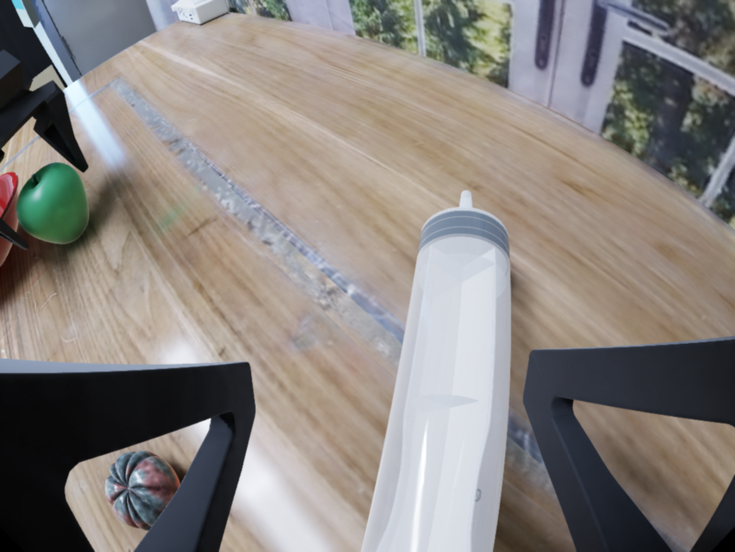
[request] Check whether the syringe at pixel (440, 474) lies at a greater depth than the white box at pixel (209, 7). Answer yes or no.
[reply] No
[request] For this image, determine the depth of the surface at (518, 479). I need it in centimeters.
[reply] About 14.4 centimeters
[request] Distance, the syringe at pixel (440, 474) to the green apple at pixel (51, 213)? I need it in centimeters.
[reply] About 31.3 centimeters
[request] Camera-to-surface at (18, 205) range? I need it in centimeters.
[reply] About 20.5 centimeters
